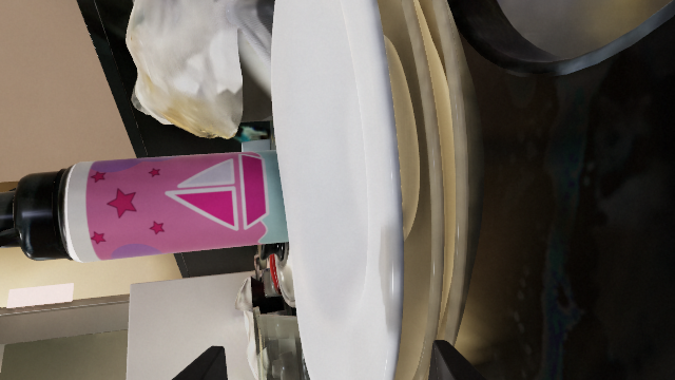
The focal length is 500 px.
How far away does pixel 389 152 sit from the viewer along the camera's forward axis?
0.371 ft

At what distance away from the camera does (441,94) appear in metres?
0.141

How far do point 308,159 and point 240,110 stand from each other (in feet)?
0.984

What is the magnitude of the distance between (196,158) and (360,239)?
157 millimetres

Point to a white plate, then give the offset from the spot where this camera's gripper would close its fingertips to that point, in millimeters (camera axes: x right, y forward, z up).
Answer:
(363, 203), offset (15, 141, 33)

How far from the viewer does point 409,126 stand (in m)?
0.186

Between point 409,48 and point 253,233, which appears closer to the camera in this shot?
point 409,48

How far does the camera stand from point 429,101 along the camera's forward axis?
0.127 metres

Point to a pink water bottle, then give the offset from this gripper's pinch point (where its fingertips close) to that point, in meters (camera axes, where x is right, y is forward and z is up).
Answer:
[234, 210], offset (-0.068, 0.231, 0.025)

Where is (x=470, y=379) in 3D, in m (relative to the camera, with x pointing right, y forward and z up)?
(0.023, 0.088, -0.033)

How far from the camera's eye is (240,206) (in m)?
0.343

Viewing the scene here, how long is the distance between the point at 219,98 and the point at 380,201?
0.469 m

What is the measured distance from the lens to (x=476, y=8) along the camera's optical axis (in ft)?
0.594

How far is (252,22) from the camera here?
531mm

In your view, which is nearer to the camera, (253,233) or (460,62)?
(460,62)

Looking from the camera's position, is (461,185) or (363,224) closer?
(461,185)

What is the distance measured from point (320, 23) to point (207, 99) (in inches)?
13.47

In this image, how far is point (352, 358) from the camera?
18.0cm

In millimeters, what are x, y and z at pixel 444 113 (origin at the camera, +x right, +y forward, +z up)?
(30, 140, 21)
